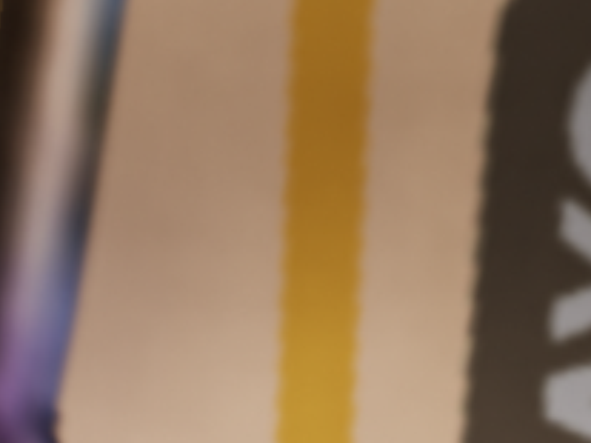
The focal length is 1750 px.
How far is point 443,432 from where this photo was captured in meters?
0.12

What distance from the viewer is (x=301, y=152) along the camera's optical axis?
114 mm

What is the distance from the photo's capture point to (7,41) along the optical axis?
120mm

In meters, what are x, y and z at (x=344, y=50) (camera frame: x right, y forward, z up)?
(0.003, 0.112, 0.011)

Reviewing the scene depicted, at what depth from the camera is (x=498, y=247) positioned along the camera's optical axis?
11.3 centimetres

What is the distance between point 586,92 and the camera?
110mm

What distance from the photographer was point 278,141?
11.4cm

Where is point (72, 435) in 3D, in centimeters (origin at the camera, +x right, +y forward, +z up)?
(-1.5, 12.2, -1.5)

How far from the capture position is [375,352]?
116mm

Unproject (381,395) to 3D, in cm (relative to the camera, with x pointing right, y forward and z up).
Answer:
(0.6, 11.7, -1.2)

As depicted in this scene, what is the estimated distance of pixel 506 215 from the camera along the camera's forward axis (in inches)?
4.45

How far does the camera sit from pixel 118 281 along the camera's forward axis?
11.8cm

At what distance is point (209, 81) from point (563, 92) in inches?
0.90

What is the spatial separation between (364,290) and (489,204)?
1.0cm

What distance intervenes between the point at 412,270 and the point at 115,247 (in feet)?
0.07
